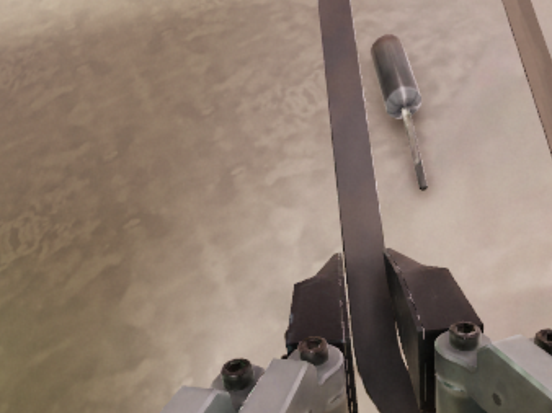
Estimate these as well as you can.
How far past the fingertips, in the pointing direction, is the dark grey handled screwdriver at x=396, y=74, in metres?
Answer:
Around 0.226m to go.
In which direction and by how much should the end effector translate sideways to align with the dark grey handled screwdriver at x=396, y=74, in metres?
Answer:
Something like 0.042m right.
